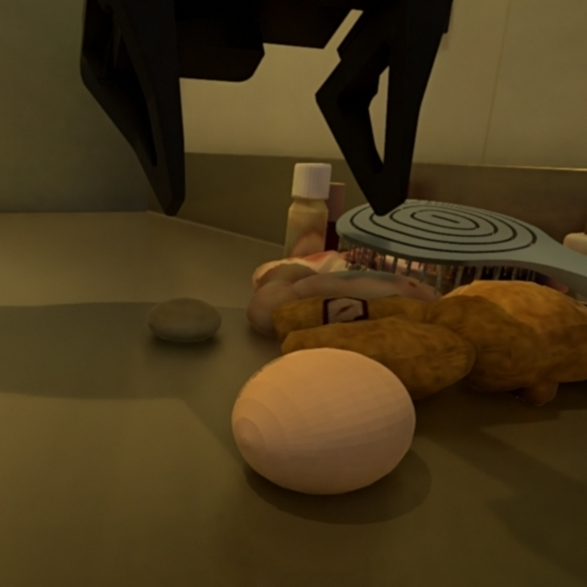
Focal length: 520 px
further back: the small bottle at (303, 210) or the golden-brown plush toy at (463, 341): The small bottle.
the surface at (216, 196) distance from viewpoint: 66 centimeters.
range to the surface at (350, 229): 32 centimeters.
